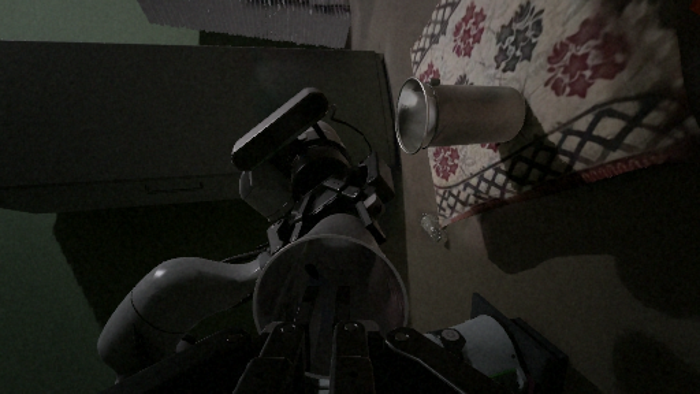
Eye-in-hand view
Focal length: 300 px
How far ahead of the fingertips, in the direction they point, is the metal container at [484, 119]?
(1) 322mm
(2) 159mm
(1)

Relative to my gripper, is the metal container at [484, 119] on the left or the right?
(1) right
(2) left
(1)

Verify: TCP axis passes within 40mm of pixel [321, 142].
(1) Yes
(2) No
(2)

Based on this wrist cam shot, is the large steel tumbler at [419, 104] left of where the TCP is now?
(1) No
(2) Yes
(1)

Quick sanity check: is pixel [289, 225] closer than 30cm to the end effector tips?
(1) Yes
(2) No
(1)

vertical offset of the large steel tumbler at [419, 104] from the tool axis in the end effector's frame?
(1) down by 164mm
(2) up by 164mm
(2)

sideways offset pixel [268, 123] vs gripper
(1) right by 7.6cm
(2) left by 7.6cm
(2)

